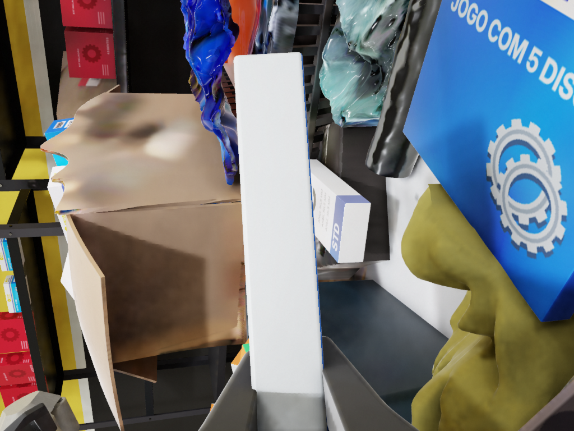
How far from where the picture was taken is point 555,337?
0.188 m

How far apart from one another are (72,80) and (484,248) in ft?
4.809

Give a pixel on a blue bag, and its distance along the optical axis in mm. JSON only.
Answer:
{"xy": [203, 21], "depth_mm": 471}

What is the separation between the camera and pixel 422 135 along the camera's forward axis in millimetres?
257

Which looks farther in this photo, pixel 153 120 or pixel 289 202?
pixel 153 120

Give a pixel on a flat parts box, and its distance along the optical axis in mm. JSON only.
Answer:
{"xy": [282, 112], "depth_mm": 94}

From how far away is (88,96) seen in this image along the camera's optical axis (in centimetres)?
142.4

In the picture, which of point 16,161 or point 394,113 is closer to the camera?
point 394,113

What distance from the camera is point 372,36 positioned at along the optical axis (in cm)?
40.6

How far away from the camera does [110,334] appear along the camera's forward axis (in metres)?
0.588

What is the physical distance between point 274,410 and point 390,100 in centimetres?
32.1

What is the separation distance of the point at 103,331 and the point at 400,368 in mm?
272

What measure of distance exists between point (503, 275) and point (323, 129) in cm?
33.1

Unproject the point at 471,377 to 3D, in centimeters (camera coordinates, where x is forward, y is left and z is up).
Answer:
(21.3, -7.6, -6.7)

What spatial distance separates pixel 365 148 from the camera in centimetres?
46.7

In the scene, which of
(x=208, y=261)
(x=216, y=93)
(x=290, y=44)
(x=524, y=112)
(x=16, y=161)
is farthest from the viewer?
(x=16, y=161)

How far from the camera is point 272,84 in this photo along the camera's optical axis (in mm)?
95

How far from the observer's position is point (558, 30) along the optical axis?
17.2 centimetres

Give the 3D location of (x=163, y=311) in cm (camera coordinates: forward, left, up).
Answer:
(58.7, 14.0, -10.9)
